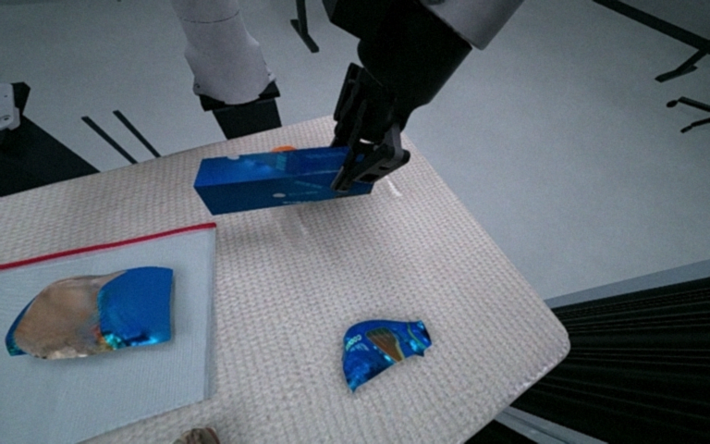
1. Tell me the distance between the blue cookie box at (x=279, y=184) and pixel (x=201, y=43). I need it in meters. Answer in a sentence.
In the real scene, the blue cookie box at (x=279, y=184) and pixel (x=201, y=43) are separated by 0.394 meters, point to point.
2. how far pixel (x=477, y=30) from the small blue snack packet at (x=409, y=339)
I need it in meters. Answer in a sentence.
The segment joining pixel (x=477, y=30) and the small blue snack packet at (x=409, y=339) has a length of 0.293 meters.
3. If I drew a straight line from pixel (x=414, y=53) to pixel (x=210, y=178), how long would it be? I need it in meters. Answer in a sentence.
The 3D distance between pixel (x=414, y=53) and pixel (x=210, y=178) comes to 0.214 meters.
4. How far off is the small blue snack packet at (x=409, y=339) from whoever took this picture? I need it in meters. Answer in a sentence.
The depth of the small blue snack packet at (x=409, y=339) is 0.274 meters.
